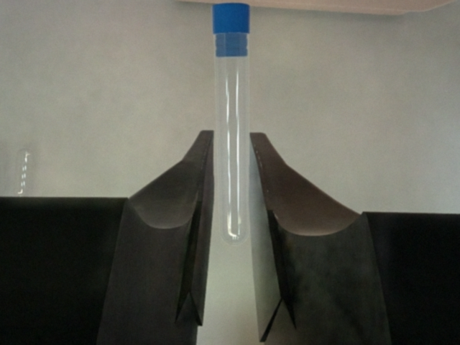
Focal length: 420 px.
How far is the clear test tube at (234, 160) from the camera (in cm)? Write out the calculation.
Physical size ≈ 7.4 cm
Edges: (231, 33), (237, 245)
Size in pixels = √((237 − 231)² + (245 − 33)²) = 212 px
Depth = focal length × physical size ÷ size in pixels = 420 × 7.4 ÷ 212 = 14.7 cm
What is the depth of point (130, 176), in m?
0.310
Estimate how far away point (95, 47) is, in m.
0.297
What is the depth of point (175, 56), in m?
0.298
